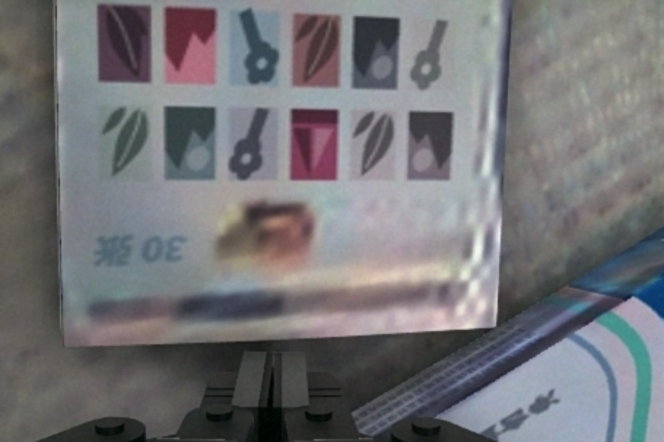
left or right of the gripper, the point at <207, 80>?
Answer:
Looks like left.
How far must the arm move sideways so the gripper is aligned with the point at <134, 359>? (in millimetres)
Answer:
That's 33 millimetres left.
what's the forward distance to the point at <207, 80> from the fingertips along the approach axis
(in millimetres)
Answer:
Estimated 5 millimetres.
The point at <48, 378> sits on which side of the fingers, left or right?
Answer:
left
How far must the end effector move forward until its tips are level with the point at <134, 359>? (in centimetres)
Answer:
1.4 centimetres along the approach axis.
